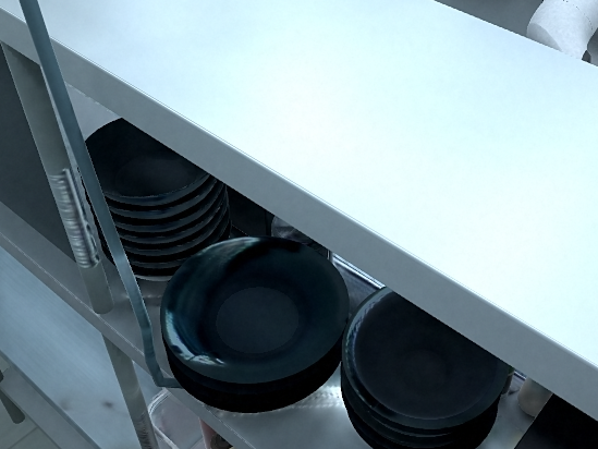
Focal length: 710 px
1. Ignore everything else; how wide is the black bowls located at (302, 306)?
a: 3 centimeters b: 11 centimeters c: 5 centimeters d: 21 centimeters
d
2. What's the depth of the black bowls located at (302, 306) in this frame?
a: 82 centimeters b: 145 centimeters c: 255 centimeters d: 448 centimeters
a
